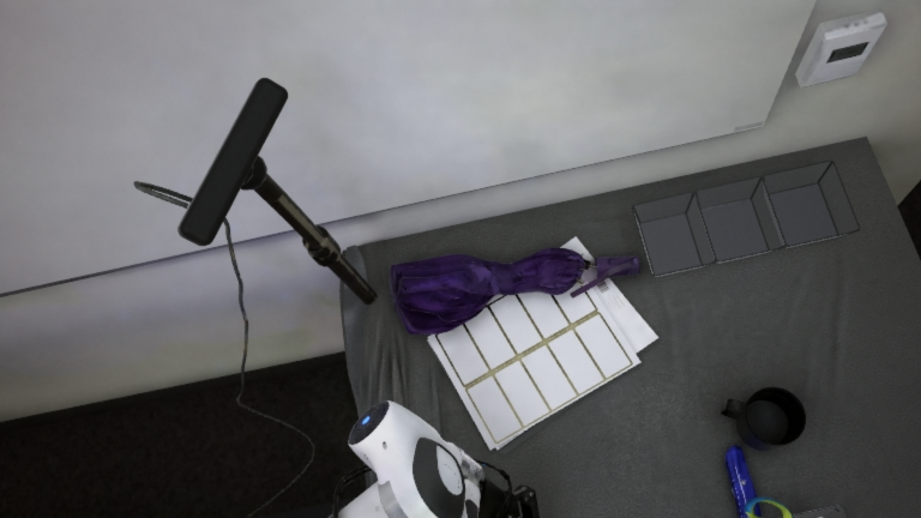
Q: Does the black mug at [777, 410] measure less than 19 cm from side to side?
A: Yes.
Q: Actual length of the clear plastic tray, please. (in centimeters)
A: Roughly 33 cm at its longest.
